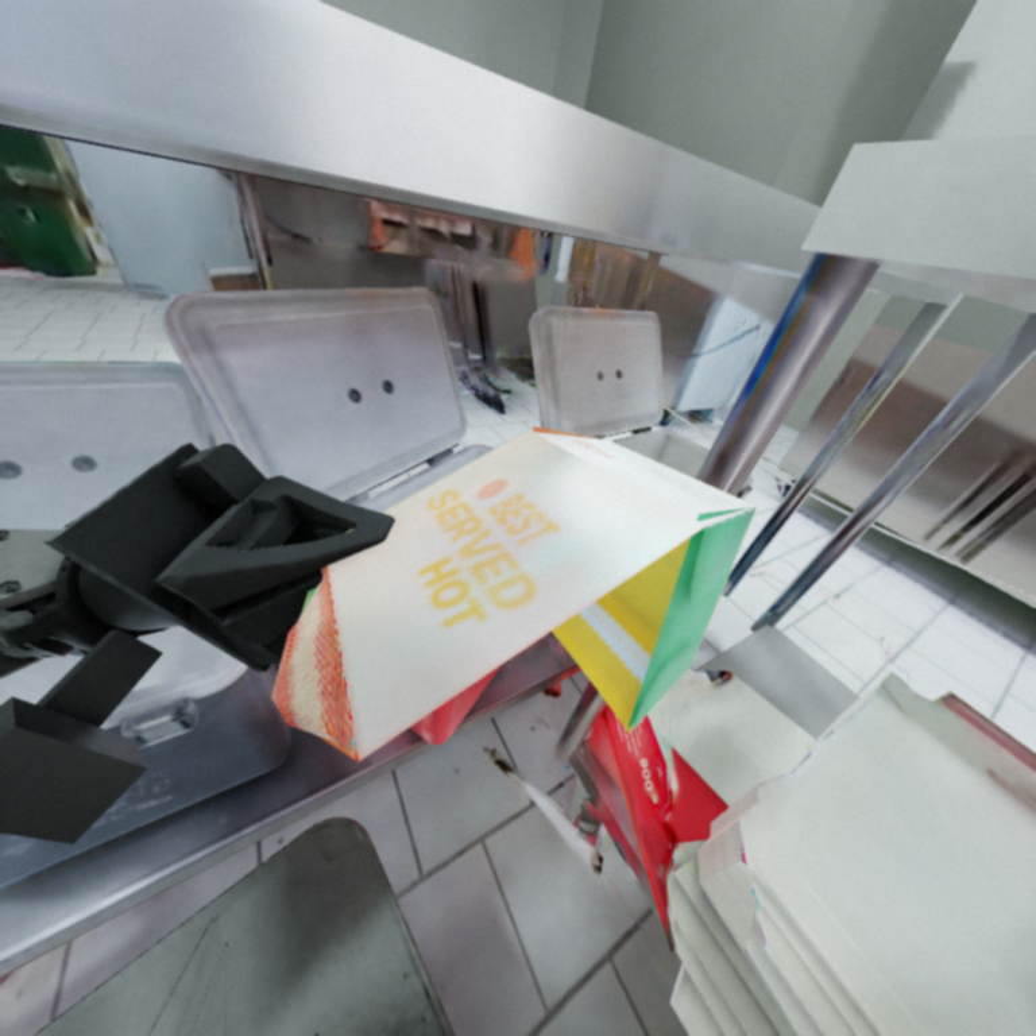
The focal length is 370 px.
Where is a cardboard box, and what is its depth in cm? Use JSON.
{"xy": [495, 579], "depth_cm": 11.7}
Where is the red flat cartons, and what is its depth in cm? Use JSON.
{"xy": [657, 787], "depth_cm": 47.1}
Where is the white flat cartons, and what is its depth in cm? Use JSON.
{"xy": [681, 873], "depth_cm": 40.7}
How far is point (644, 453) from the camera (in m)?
0.858
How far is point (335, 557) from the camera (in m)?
0.151
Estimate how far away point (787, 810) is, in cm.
34.7
